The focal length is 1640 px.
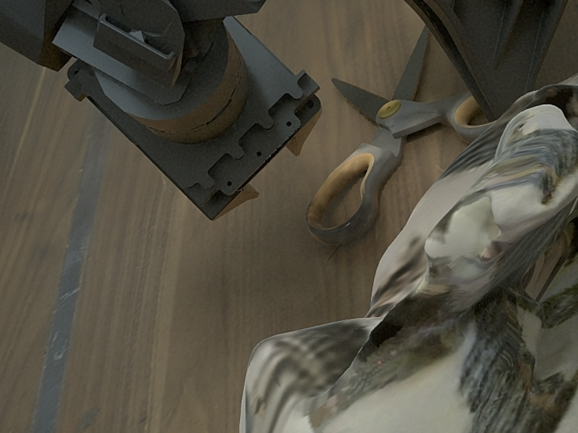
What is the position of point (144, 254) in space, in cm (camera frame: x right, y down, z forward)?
(-8.9, 2.3, 100.3)

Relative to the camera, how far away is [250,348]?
850mm

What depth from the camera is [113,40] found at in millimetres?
625

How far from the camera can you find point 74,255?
1.059 m

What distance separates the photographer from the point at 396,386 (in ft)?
1.742

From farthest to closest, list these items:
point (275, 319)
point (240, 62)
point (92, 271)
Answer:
point (92, 271), point (275, 319), point (240, 62)

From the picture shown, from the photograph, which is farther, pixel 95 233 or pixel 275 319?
pixel 95 233

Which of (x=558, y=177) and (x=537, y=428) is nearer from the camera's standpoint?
(x=558, y=177)

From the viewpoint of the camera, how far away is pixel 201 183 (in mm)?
772

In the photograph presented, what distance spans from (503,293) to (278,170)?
0.443m

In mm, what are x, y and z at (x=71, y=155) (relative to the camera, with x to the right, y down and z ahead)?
(-158, -44, 1190)

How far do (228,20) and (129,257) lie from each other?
273 millimetres

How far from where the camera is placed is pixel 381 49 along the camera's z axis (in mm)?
1023

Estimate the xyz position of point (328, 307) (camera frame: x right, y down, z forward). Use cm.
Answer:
(2.0, 4.6, 83.6)

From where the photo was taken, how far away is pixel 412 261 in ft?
2.098

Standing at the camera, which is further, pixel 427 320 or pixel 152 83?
pixel 152 83

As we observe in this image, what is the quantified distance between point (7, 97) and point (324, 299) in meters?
0.601

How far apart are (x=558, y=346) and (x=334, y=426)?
83mm

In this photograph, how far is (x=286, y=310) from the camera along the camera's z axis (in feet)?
2.812

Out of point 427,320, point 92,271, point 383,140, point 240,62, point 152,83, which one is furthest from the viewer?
point 92,271

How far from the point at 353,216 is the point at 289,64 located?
9.82 inches

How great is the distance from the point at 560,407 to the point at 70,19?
0.871ft

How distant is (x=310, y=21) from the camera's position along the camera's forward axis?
1.120 metres
